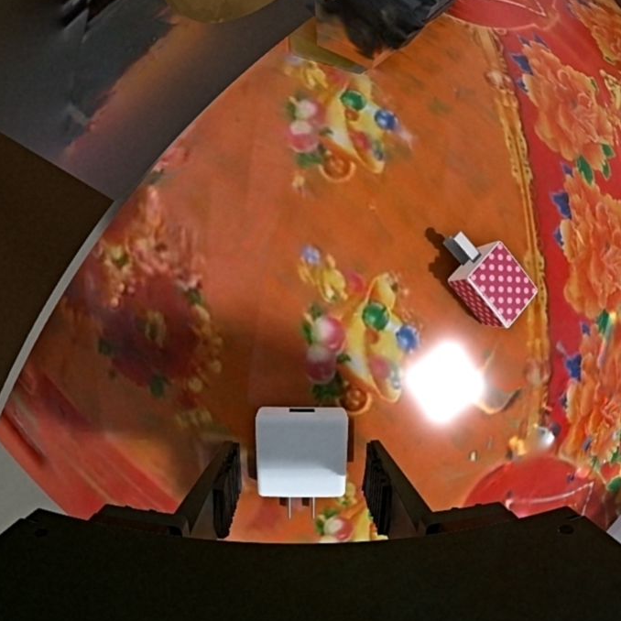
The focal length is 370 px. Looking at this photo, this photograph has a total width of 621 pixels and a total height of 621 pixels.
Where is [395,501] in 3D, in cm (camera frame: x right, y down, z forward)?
(3.0, 6.6, 11.4)

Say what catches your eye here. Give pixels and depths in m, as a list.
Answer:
- white charger [312, 460]: 0.166 m
- pink patterned charger [484, 292]: 0.157 m

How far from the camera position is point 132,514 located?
8.1 centimetres

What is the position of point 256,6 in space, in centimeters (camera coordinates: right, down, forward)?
(-6.8, -40.6, 36.7)

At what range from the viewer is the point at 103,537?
0.07 meters

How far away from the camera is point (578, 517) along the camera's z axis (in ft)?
0.22

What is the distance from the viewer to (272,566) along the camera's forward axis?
63 mm

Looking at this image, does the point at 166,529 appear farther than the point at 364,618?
Yes

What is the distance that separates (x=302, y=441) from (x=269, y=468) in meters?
0.02

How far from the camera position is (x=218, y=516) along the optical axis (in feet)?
0.38

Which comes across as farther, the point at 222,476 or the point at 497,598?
the point at 222,476

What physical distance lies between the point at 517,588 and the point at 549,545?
0.060 ft

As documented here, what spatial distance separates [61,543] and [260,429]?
112 millimetres

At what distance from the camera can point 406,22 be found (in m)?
0.14

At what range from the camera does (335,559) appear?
2.59 inches

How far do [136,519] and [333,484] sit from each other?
0.11 m

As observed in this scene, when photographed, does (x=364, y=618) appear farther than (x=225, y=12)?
No

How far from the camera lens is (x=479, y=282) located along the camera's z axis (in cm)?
15.7
